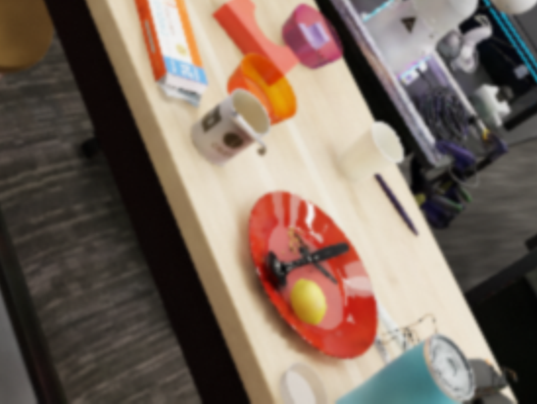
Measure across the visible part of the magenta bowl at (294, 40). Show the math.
Real size ≈ 10.7 cm
Opposite edges: (291, 13), (330, 62)
Size in the image = sqrt((330 - 291)^2 + (62 - 13)^2) = 63 px
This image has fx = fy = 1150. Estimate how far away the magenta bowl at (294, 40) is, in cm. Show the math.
Distance from the camera = focal length * real size / size in the image = 1150 * 10.7 / 63 = 195.3 cm
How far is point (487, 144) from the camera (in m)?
2.577
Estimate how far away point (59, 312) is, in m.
2.603
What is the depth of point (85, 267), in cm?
273.3
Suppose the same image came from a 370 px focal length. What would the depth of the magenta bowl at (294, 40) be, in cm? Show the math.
Distance from the camera = focal length * real size / size in the image = 370 * 10.7 / 63 = 62.8 cm
